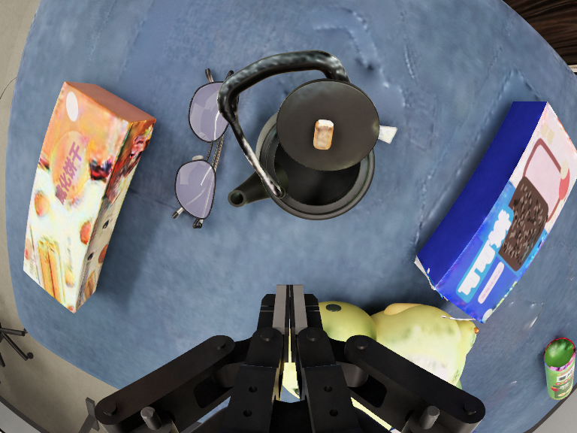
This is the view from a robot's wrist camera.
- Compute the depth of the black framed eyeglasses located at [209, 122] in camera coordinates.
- 21.3 centimeters.
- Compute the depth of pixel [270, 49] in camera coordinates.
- 21.0 centimeters.
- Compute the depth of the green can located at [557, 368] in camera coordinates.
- 28.3 centimeters.
